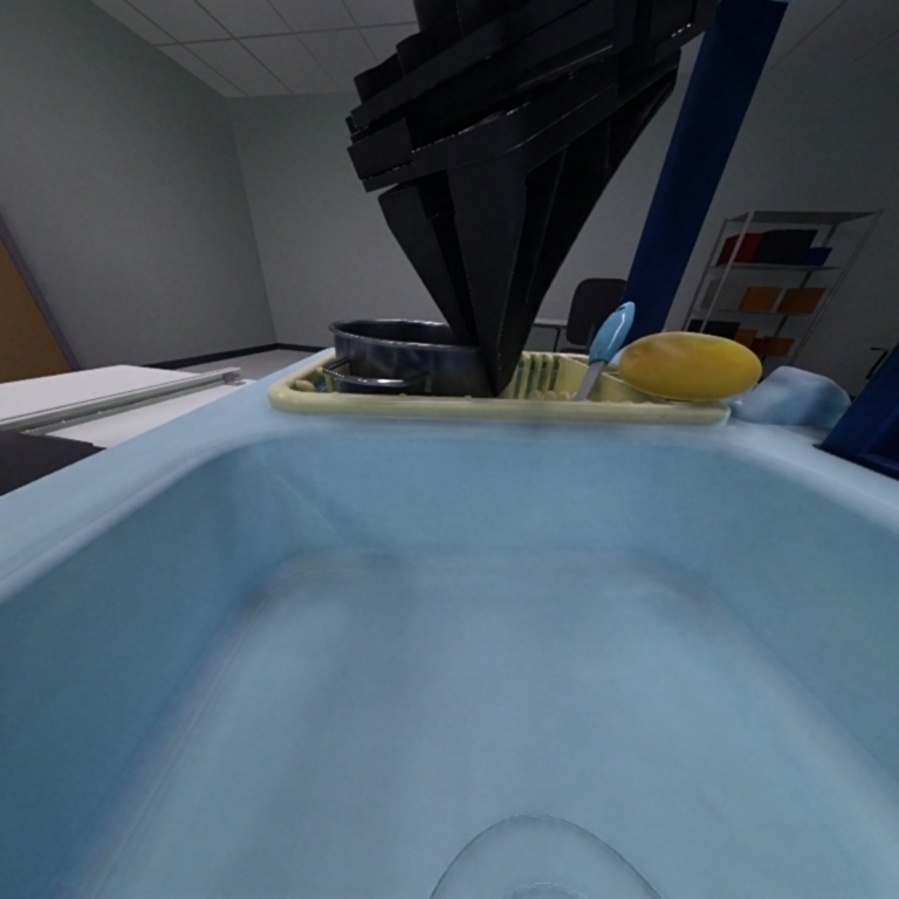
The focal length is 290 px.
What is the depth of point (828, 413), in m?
0.118
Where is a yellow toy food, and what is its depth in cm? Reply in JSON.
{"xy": [694, 375], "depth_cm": 11.1}
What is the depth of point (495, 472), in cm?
10.4
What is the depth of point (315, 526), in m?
0.109
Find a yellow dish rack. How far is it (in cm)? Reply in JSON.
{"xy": [664, 412], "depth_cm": 11.0}
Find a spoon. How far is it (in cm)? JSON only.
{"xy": [608, 340], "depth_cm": 16.9}
